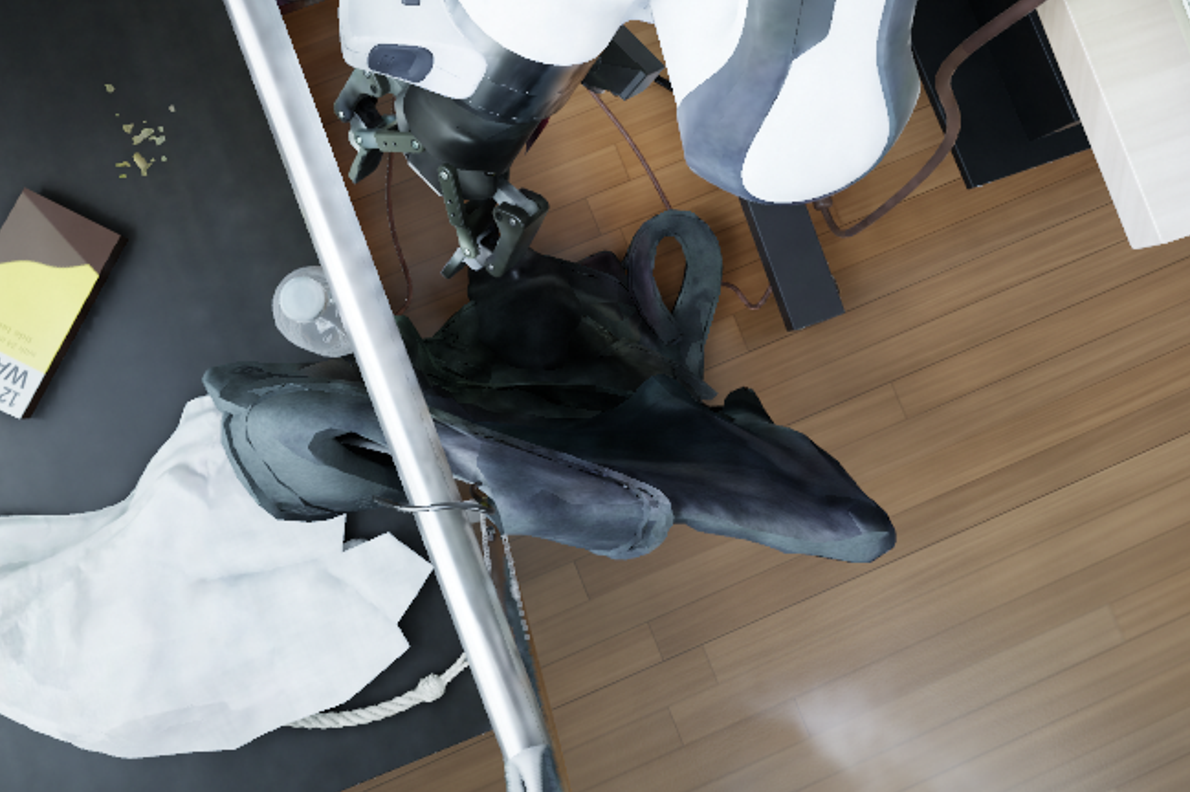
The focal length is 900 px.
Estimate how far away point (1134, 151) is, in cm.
54.3
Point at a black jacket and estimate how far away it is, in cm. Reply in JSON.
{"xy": [554, 358], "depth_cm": 112.2}
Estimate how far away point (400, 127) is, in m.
0.547
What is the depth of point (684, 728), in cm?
121.6
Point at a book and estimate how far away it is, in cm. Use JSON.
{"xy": [8, 352], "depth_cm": 74.8}
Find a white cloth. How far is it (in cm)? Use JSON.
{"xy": [55, 615], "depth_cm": 68.2}
